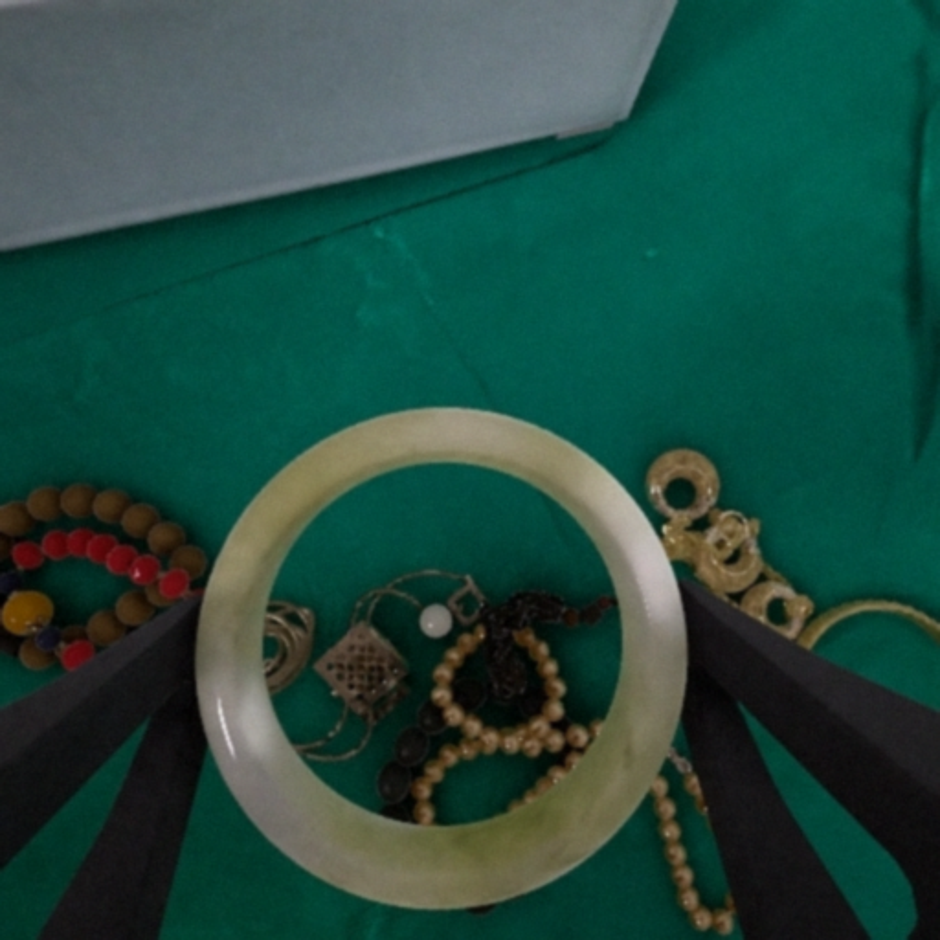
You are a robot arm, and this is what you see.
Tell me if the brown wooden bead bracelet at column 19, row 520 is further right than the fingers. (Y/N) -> N
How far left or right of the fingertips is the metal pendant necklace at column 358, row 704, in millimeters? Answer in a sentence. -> The TCP must translate sideways to align with the metal pendant necklace at column 358, row 704, by 31 millimeters left.
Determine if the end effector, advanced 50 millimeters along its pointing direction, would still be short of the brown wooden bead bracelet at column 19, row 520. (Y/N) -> Y
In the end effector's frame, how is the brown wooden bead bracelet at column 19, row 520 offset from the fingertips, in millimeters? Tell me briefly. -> It's 150 millimeters left, 50 millimeters down and 108 millimeters forward.
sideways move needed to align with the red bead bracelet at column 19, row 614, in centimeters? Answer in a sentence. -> Measured left/right from the fingertips, the red bead bracelet at column 19, row 614 sits 14.2 centimeters left.
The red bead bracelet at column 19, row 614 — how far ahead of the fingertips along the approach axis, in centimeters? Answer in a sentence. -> Ignoring sideways offset, the red bead bracelet at column 19, row 614 is ahead of the fingertips along the approach axis by 8.1 centimeters.
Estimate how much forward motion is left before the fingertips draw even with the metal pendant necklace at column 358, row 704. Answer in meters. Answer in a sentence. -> Ignoring sideways offset, the metal pendant necklace at column 358, row 704 is ahead of the fingertips along the approach axis by 0.067 meters.
